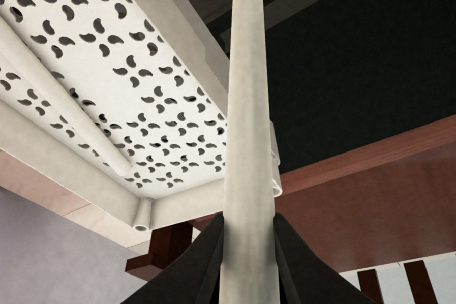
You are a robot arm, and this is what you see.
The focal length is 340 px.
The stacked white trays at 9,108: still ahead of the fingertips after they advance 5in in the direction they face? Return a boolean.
True

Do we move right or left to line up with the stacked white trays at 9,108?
Left

